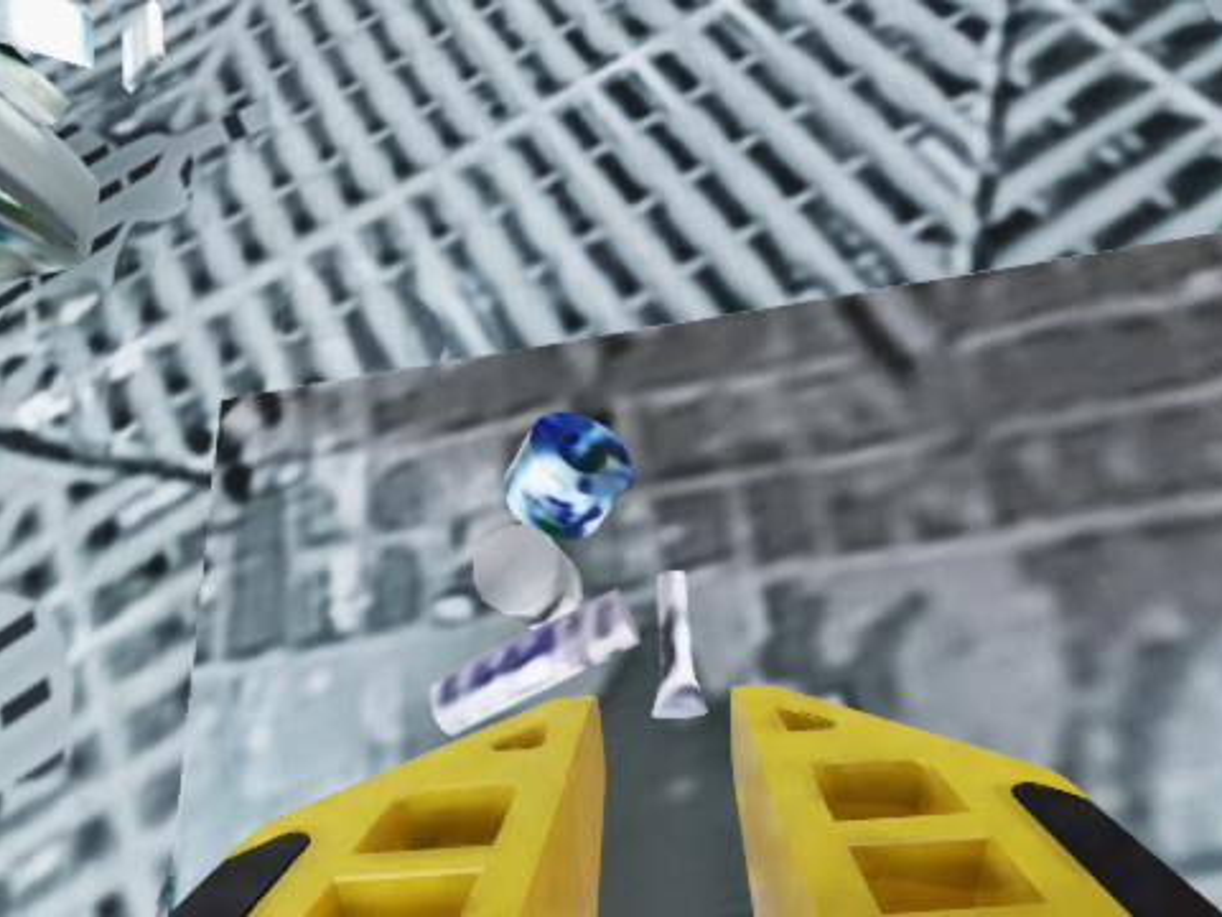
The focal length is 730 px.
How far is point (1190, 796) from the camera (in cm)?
10.3
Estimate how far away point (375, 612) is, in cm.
13.1
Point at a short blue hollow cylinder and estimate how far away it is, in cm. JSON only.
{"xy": [546, 472], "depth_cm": 11.3}
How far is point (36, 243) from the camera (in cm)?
16.4
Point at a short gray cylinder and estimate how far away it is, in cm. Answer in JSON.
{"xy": [505, 561], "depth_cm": 11.3}
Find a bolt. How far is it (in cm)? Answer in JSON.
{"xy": [673, 622], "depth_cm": 11.6}
